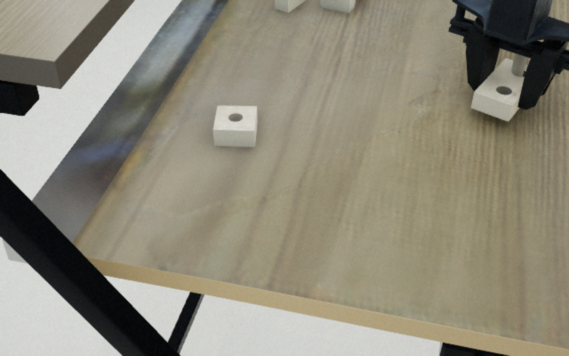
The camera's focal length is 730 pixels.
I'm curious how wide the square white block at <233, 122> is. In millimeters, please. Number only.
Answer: 30
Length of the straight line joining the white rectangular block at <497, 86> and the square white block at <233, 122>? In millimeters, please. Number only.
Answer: 196
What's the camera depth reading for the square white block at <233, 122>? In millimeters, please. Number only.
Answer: 516
